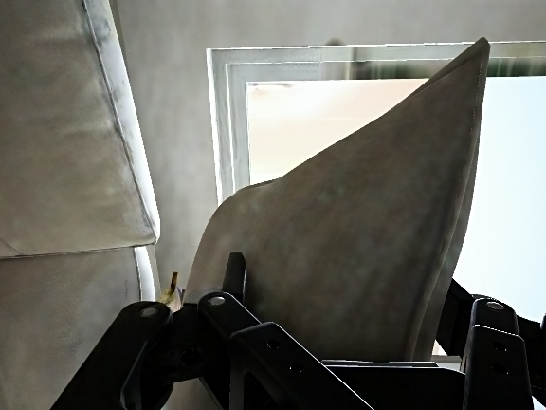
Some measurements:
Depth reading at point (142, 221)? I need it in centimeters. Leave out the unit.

63.3

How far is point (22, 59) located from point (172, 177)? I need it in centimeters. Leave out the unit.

42.6

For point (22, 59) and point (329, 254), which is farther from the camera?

point (22, 59)

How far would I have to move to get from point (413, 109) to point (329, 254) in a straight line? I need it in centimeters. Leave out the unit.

5.8

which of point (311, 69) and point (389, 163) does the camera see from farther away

point (311, 69)

